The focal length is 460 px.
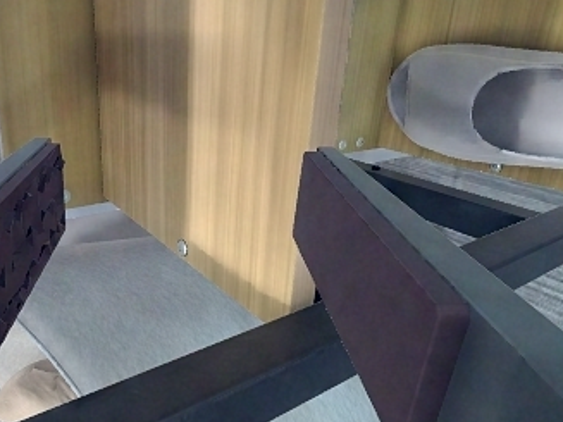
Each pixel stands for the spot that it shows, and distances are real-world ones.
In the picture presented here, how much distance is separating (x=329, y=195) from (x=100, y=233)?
1229mm

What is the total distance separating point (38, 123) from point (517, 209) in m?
0.354

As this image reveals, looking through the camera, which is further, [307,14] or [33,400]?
[33,400]

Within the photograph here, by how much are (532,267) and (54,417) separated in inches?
10.91

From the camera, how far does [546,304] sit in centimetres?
83.5

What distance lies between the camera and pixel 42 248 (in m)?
0.074

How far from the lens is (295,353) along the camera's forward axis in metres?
0.182

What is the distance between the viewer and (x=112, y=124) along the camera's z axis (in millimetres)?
332

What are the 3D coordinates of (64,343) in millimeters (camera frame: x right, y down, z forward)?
(-281, 173, 550)

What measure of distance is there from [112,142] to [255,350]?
226 millimetres

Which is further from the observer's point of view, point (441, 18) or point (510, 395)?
point (441, 18)

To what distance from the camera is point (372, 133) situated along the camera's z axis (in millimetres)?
605

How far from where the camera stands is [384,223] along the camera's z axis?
0.065 meters

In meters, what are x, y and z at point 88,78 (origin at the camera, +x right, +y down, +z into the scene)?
(-0.152, -0.105, 0.335)

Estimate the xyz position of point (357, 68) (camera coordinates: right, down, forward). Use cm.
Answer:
(7.9, -16.2, 54.7)

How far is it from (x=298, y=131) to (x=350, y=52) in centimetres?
37.4

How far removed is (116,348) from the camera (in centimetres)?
58.0

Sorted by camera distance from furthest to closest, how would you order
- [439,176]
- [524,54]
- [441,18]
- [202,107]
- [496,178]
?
[439,176] > [496,178] > [441,18] > [524,54] > [202,107]

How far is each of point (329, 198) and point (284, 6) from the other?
5.15 inches

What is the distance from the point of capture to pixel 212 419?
0.156m

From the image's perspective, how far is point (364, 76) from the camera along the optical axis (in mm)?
559

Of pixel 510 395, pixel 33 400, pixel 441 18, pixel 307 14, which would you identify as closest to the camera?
pixel 510 395

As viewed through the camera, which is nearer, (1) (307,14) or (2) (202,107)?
(1) (307,14)
